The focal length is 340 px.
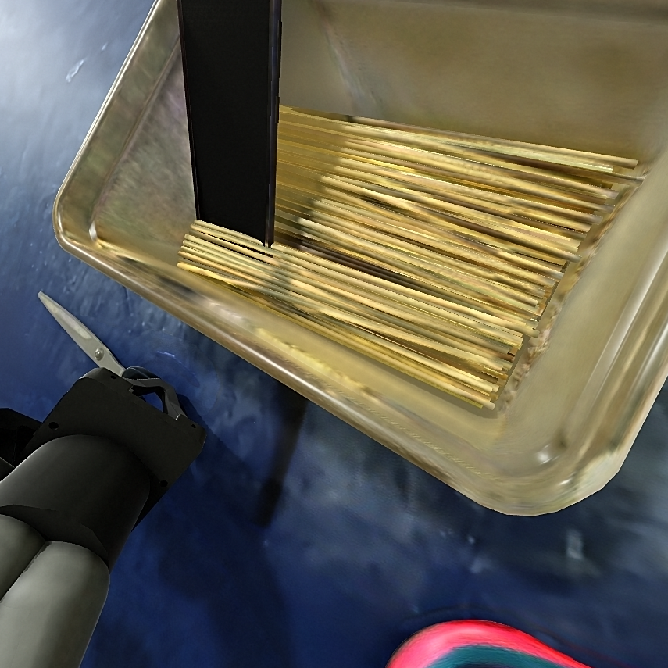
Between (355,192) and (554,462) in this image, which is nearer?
(554,462)

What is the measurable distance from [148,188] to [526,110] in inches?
8.99

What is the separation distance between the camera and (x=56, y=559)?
0.380ft

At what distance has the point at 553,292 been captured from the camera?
19.5cm

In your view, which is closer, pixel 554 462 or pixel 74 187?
pixel 554 462

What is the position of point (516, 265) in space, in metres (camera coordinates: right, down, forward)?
(0.099, -0.036, 0.183)

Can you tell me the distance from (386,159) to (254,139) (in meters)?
0.079

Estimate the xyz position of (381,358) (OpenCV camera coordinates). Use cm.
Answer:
(2.9, 1.5, 20.2)

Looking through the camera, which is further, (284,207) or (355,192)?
(284,207)

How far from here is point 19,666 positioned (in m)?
0.099

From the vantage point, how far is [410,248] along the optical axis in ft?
0.670

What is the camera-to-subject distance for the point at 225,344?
0.140 m

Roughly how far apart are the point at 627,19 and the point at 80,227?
27.7cm

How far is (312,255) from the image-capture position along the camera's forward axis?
0.241 meters

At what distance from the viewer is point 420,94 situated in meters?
0.199

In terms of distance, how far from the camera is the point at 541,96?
0.165m

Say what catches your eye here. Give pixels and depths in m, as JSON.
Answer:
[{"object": "thin stick", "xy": [537, 177], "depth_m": 0.175}, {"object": "black smartphone", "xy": [213, 14], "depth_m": 0.192}, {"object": "black handled scissors", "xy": [62, 314], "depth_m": 0.335}]

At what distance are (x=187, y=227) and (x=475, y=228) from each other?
0.680 feet
